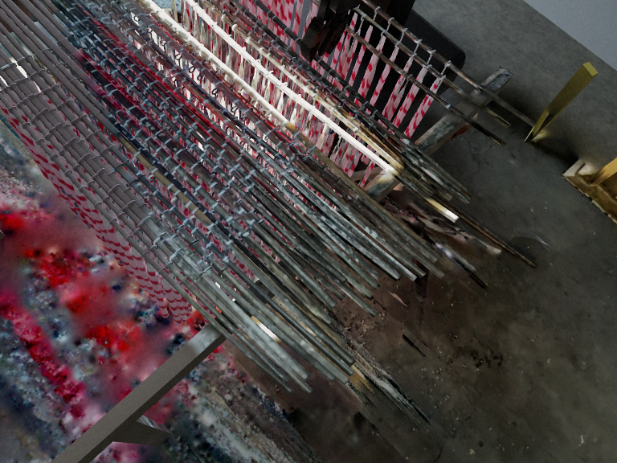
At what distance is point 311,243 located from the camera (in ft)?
2.537

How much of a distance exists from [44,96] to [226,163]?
0.389 metres

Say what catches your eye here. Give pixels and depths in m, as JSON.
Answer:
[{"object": "grey rod", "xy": [370, 108], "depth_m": 0.922}]

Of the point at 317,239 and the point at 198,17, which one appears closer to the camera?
the point at 317,239

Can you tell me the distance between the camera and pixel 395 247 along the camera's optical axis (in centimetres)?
78.7

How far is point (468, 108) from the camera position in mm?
968

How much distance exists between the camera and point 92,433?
2.025ft

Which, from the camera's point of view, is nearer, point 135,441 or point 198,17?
point 135,441

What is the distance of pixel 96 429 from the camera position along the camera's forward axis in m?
0.620

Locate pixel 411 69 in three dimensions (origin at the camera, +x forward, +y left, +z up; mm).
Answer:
(1599, -353, 554)

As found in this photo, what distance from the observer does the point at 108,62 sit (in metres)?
0.880

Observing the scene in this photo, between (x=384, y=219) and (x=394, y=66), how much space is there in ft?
1.252

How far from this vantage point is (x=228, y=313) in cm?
70.0

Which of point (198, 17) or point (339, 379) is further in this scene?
point (198, 17)

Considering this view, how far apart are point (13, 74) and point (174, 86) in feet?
0.914

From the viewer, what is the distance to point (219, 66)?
2.999ft

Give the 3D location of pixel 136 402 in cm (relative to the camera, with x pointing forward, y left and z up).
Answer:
(63.7, 23.5, -23.3)

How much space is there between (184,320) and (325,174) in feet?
1.464
